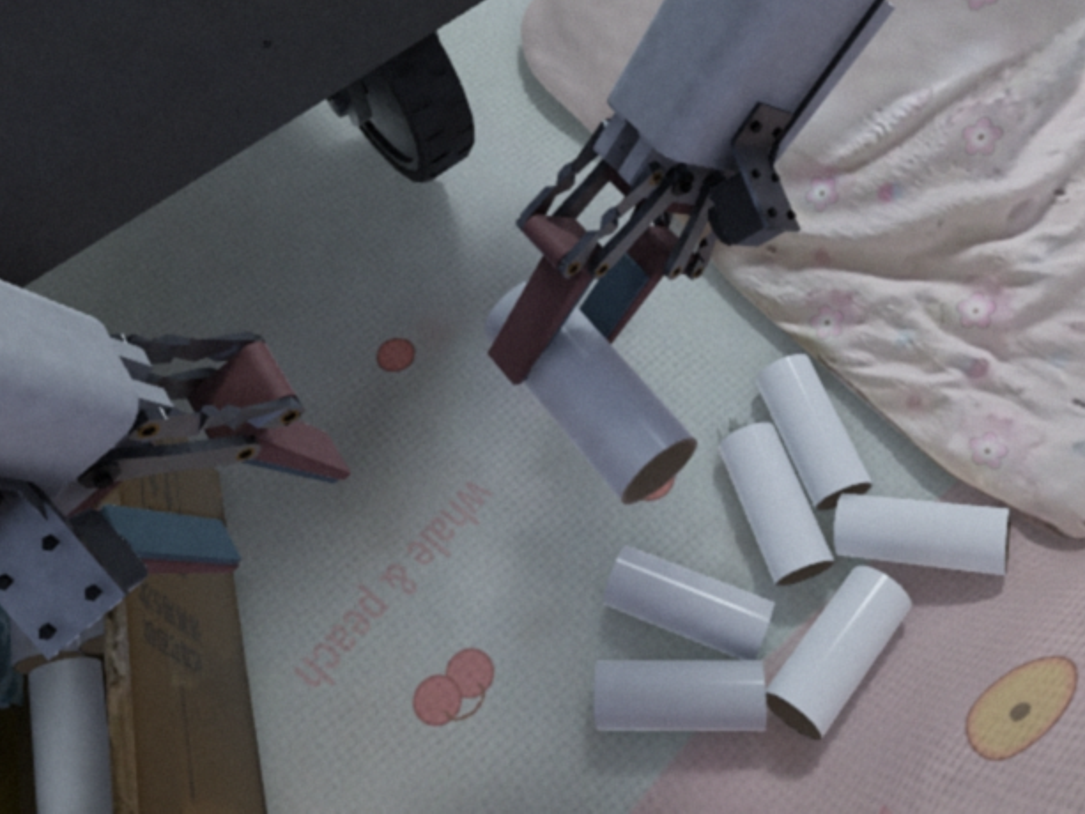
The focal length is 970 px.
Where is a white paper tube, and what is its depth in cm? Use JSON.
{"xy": [620, 453], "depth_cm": 39.3}
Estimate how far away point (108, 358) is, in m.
0.249
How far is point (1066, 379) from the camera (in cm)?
59.5
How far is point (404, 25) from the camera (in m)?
0.571
